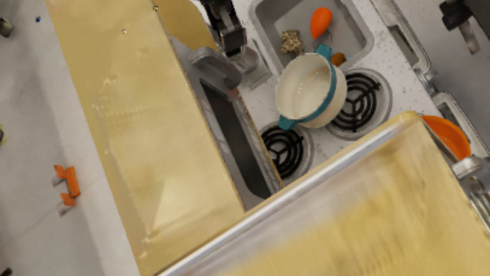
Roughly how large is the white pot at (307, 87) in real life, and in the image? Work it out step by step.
Physical span: about 13.1 cm
Edges: (275, 106), (342, 74)
Span in the image = sqrt((342 - 275)^2 + (106 - 74)^2) = 74 px
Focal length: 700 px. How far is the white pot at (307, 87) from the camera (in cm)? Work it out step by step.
Distance = focal length * physical span / span in the image = 700 * 13.1 / 74 = 123.9 cm
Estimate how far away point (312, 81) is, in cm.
129.6
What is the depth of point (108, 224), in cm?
222.9
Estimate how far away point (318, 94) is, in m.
1.278
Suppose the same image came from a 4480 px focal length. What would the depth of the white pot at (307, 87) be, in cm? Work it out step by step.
Distance = focal length * physical span / span in the image = 4480 * 13.1 / 74 = 793.1 cm
